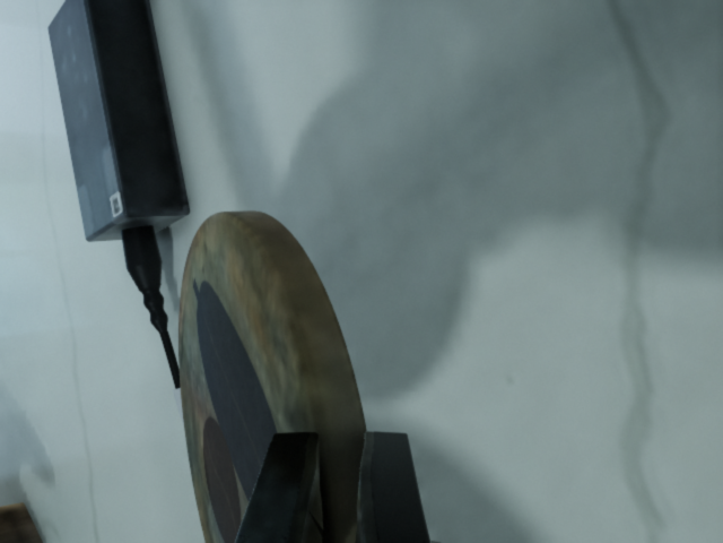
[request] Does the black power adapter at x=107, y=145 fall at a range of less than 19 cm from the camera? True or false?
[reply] false
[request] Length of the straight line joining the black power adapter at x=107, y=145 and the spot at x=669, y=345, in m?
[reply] Somewhere around 0.230 m.
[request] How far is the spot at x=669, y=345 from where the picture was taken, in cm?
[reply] The depth is 14.1 cm.
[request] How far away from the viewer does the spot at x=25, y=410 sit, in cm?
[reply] The spot at x=25, y=410 sits about 50.2 cm away.
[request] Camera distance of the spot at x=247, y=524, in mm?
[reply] That's 72 mm.
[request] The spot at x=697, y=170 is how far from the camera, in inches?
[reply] Looks like 5.3 in.
